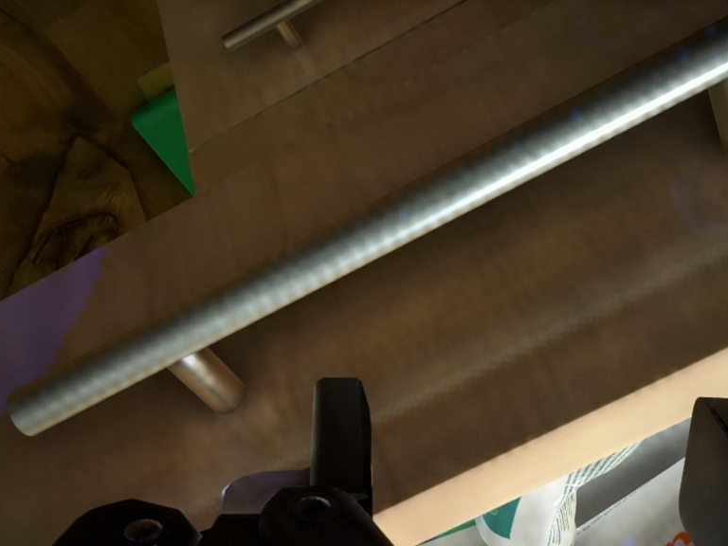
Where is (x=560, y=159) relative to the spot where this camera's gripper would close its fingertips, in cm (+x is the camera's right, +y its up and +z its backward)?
(1.4, 4.8, -3.8)

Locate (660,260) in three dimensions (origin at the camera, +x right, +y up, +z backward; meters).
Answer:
(0.060, 0.003, -0.216)

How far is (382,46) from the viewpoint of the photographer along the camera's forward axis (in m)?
0.638

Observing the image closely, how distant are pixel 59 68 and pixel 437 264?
2.842 ft

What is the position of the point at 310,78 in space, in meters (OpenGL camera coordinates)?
(-0.033, 0.119, -0.647)

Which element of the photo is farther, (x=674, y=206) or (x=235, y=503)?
(x=674, y=206)

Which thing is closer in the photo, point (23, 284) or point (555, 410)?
point (555, 410)

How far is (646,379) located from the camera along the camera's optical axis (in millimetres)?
202

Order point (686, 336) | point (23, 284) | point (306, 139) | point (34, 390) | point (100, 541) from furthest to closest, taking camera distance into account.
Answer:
point (23, 284), point (306, 139), point (34, 390), point (686, 336), point (100, 541)

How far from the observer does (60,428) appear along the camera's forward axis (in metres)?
0.261

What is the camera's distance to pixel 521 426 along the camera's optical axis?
0.681 ft

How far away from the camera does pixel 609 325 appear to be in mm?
212

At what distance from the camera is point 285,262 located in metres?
0.216

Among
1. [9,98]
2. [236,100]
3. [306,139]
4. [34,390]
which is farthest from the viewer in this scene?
[9,98]

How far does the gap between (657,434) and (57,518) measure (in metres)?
0.221

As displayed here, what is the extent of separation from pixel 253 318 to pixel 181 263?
0.211 feet

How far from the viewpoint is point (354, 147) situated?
0.904 feet

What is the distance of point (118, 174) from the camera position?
3.687 feet

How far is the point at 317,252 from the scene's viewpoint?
214mm

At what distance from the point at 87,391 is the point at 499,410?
86 mm

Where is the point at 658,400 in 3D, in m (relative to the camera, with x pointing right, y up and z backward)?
(0.057, -0.025, -0.206)

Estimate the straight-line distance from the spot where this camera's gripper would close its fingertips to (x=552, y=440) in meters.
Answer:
0.038

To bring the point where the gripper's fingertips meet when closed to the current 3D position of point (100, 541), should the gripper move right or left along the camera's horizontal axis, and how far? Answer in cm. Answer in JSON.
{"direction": "left", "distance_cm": 5.2}

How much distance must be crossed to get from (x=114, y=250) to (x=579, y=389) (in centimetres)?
14.3

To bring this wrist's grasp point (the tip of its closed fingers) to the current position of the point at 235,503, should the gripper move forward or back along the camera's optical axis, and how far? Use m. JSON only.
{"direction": "back", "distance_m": 0.041}

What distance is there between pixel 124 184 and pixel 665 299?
983 millimetres
